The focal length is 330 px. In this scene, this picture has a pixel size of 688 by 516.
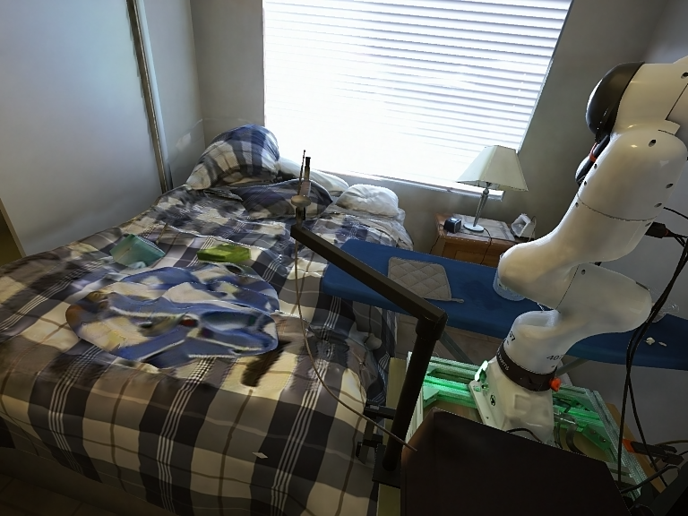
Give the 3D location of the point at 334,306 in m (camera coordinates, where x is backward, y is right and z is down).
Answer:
(-1.213, -0.035, 0.180)

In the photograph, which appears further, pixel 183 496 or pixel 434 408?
pixel 183 496

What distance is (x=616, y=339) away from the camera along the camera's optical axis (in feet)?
3.168

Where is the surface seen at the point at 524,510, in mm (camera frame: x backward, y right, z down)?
(-464, 254, 356)

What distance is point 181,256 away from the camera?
138.9cm

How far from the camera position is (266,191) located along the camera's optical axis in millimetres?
2011

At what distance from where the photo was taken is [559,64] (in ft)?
6.350

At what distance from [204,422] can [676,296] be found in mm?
1766

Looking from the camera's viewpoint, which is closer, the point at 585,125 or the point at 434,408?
the point at 434,408

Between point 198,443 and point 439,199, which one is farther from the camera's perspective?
point 439,199

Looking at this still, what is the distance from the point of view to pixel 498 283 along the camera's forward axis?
3.553 ft

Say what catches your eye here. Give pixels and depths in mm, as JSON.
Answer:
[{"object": "plaid pillow", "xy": [230, 150], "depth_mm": 2096}, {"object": "white pillow", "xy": [358, 202], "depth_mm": 2016}, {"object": "small green box", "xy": [218, 251], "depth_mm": 1324}, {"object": "teal container", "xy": [133, 255], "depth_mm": 1285}, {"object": "table lamp", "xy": [503, 167], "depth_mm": 1862}]

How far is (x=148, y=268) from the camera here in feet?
4.372

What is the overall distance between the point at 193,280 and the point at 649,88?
128.4 centimetres

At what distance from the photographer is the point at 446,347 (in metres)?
1.237

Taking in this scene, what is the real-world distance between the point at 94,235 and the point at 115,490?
96.3cm

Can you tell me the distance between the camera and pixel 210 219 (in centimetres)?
174.6

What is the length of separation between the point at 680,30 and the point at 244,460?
2573mm
